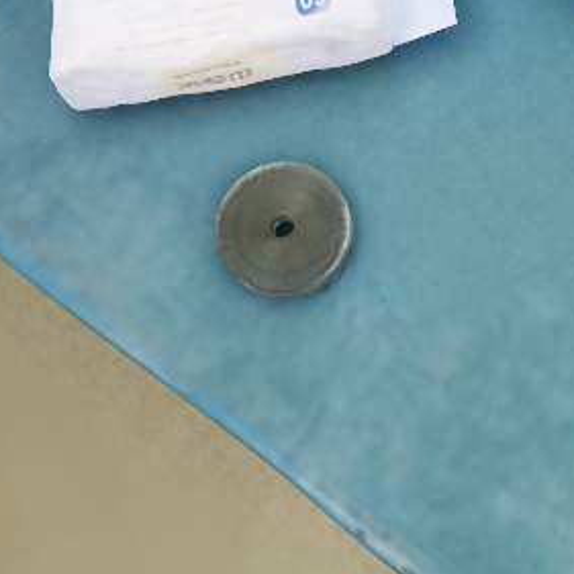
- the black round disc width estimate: 3.5 in
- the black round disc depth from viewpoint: 45.4 in
